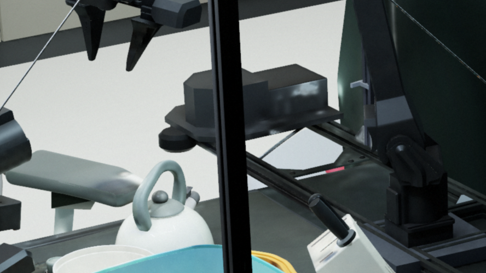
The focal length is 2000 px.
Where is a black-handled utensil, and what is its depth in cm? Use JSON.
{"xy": [325, 218], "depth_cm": 209.7}
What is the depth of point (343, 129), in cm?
281.8
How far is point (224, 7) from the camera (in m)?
1.709
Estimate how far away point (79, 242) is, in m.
2.527
